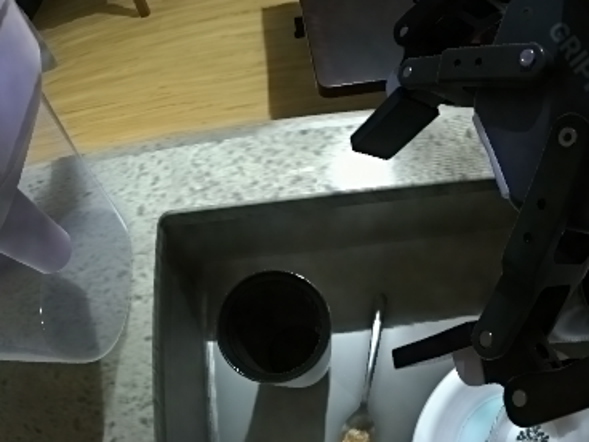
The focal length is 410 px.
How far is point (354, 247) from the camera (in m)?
0.483
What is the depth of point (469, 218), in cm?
44.1
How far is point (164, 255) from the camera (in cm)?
35.5
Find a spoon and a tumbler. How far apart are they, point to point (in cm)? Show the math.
Spoon: at (362, 437), depth ~ 38.4 cm
Tumbler: at (288, 330), depth ~ 44.0 cm
Difference in the image plane ~ 13.1 cm
Depth difference = 44.0 - 38.4 = 5.6 cm
Distance = sqrt(difference in the image plane**2 + depth difference**2) = sqrt(13.1**2 + 5.6**2) = 14.2 cm
